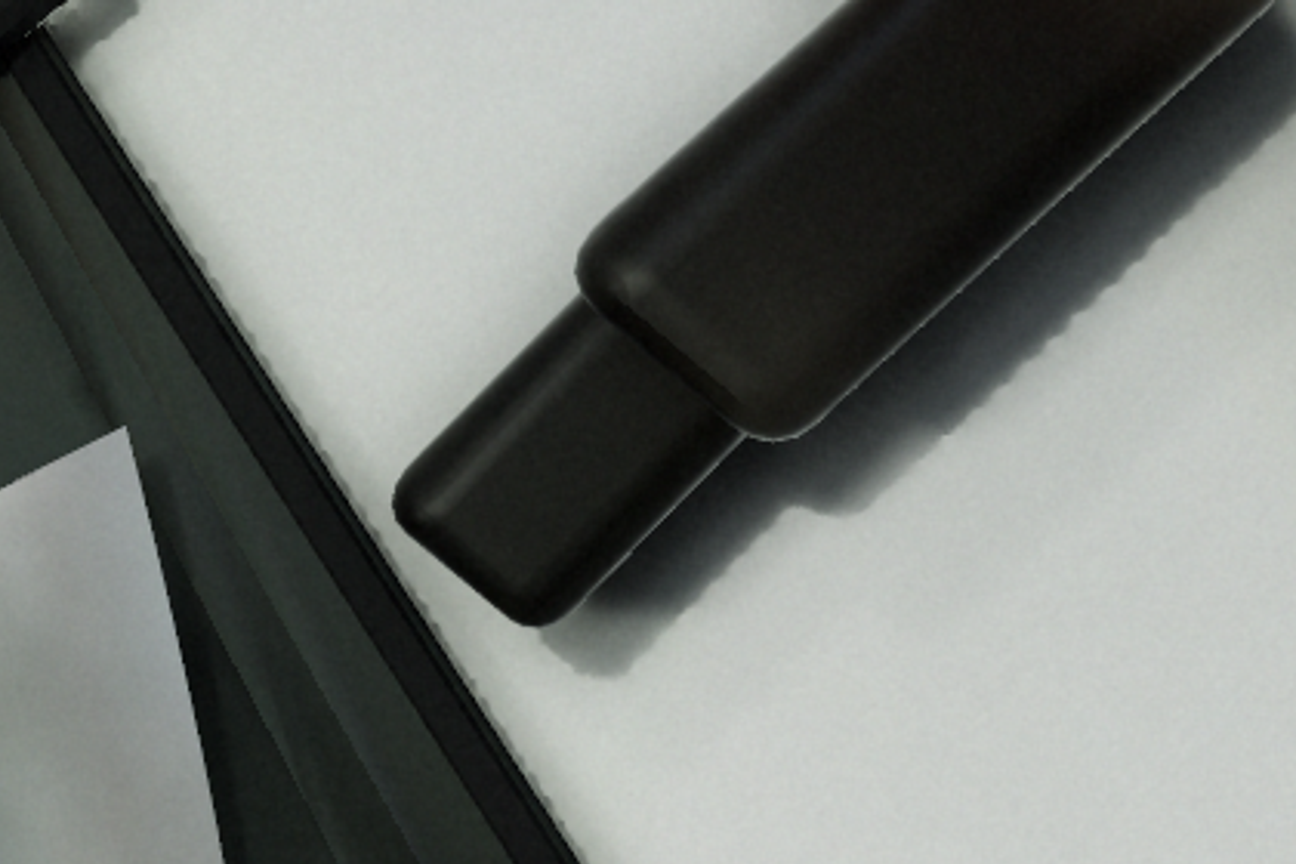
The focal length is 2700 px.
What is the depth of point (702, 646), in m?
0.18
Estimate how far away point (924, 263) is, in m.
0.17
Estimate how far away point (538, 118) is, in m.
0.19
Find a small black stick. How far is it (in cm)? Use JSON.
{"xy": [569, 476], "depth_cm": 16.8}
